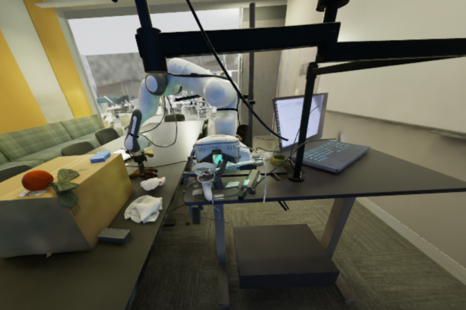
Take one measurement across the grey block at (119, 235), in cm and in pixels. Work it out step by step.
Physical span ≈ 13.2 cm
Opposite edges: (99, 234), (130, 236)
Span in the image = sqrt((130 - 99)^2 + (236 - 234)^2) = 31 px
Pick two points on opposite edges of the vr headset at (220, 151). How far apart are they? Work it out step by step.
Physical span ≈ 19.9 cm
Opposite edges: (191, 151), (239, 151)
Span in the image = 239 - 191 = 48 px
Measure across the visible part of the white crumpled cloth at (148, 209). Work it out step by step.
Physical span ≈ 19.0 cm
Opposite edges: (126, 209), (162, 209)
Span in the image = 162 - 126 = 36 px
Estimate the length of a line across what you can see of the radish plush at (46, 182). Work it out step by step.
Physical span ≈ 17.4 cm
Opposite edges: (22, 177), (73, 189)
Span in the image = sqrt((73 - 22)^2 + (189 - 177)^2) = 52 px
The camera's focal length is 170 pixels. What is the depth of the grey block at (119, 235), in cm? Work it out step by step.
Depth = focal length * physical span / span in the image = 170 * 13.2 / 31 = 72.4 cm
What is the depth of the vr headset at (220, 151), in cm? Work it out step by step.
Depth = focal length * physical span / span in the image = 170 * 19.9 / 48 = 70.5 cm
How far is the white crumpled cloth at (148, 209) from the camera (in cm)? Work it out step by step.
Depth = focal length * physical span / span in the image = 170 * 19.0 / 36 = 89.7 cm
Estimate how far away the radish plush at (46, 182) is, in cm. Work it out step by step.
Depth = focal length * physical span / span in the image = 170 * 17.4 / 52 = 56.9 cm
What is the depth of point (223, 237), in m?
1.121
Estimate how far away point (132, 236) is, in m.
0.738
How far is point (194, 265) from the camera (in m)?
1.400
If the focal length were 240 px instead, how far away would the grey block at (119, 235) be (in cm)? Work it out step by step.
Depth = focal length * physical span / span in the image = 240 * 13.2 / 31 = 102.2 cm
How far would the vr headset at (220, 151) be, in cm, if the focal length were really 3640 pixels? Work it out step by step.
Depth = focal length * physical span / span in the image = 3640 * 19.9 / 48 = 1509.1 cm
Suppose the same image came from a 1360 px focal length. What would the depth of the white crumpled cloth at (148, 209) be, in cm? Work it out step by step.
Depth = focal length * physical span / span in the image = 1360 * 19.0 / 36 = 717.8 cm
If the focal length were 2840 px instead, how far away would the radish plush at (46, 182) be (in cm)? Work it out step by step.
Depth = focal length * physical span / span in the image = 2840 * 17.4 / 52 = 950.3 cm
